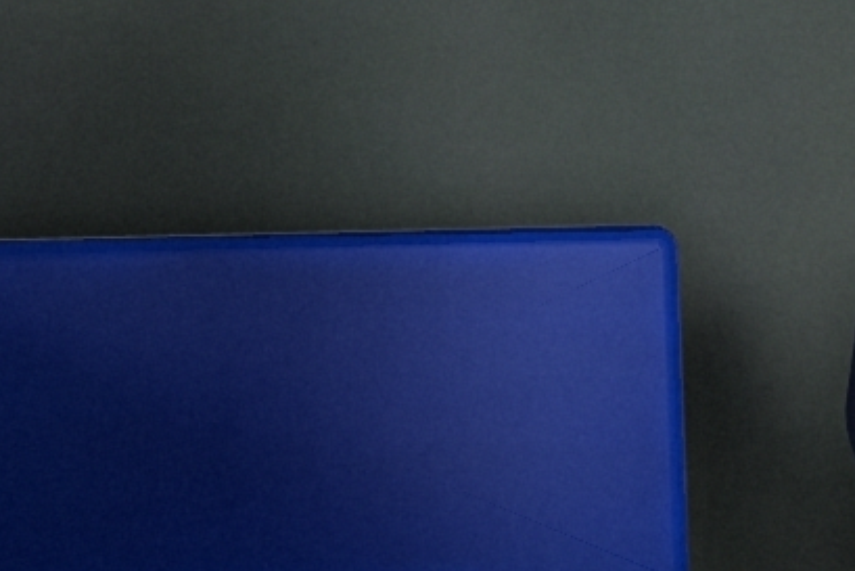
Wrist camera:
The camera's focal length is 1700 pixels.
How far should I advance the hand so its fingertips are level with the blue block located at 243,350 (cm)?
0.9 centimeters
